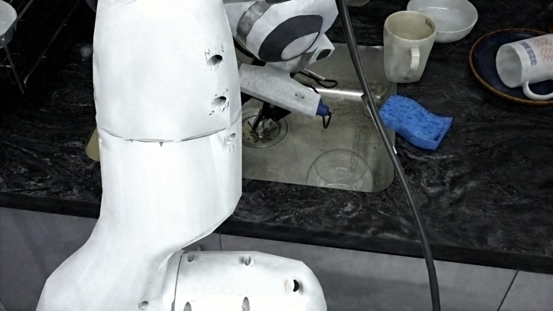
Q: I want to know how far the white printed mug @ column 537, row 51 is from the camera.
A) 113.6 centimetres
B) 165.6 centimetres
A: A) 113.6 centimetres
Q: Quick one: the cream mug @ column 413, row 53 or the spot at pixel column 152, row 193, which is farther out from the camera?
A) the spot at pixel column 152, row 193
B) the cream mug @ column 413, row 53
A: B) the cream mug @ column 413, row 53
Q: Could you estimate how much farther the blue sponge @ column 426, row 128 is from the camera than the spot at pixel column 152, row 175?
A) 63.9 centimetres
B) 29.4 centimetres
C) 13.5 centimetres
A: A) 63.9 centimetres
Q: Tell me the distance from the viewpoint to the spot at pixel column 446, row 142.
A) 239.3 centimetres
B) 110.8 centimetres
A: B) 110.8 centimetres
